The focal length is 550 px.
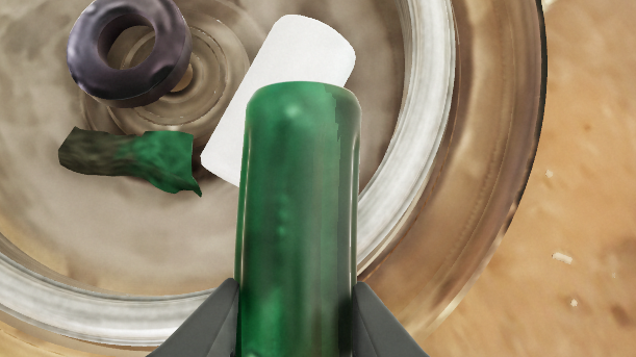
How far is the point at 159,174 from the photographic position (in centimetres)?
17.0

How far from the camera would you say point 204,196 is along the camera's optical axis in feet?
0.569

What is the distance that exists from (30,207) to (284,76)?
0.299 ft

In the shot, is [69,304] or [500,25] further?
[500,25]

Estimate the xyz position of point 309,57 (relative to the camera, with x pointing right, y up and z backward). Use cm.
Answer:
(-0.2, 3.4, -15.6)

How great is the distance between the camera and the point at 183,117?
17.0 centimetres

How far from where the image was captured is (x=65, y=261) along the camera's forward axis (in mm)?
170

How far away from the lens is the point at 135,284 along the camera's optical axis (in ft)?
0.553

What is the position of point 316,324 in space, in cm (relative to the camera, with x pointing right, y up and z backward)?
(0.0, -2.6, -9.9)

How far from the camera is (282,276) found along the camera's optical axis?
100 millimetres

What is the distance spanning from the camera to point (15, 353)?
146mm

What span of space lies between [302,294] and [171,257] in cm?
8.3

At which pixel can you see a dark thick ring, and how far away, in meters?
(168,54), 0.164 meters

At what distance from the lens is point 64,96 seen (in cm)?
17.9

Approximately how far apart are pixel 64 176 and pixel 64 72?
3.5 cm

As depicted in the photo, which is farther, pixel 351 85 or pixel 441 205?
pixel 351 85

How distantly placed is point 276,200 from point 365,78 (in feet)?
0.293

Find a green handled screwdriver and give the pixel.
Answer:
(288, 146)

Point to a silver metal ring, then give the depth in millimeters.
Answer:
(384, 188), 143 millimeters
